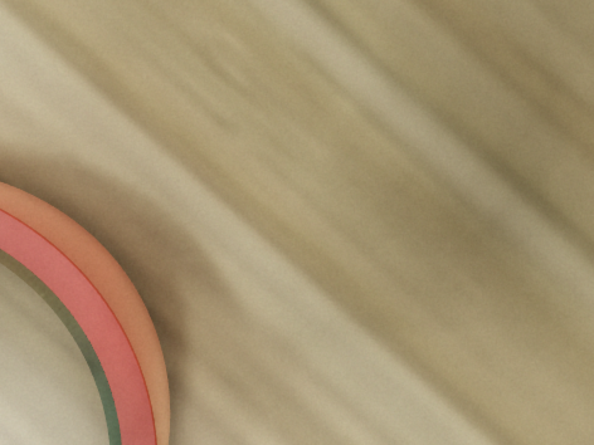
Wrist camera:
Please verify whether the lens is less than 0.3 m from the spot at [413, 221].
yes
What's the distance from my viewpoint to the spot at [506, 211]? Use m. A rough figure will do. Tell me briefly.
The spot at [506, 211] has a depth from the camera of 0.17 m.
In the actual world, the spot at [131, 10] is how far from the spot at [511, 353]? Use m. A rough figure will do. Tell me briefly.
The spot at [131, 10] and the spot at [511, 353] are 0.09 m apart.
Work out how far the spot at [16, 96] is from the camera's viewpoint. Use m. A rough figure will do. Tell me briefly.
The spot at [16, 96] appears at a camera distance of 0.16 m.
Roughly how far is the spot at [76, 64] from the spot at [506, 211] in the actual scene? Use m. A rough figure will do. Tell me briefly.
From the spot at [76, 64] to the spot at [506, 211] it is 0.08 m.
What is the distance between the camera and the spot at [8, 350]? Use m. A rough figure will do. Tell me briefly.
The camera is separated from the spot at [8, 350] by 0.16 m.
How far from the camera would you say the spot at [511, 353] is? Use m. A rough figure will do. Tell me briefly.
Looking through the camera, the spot at [511, 353] is about 0.17 m away.
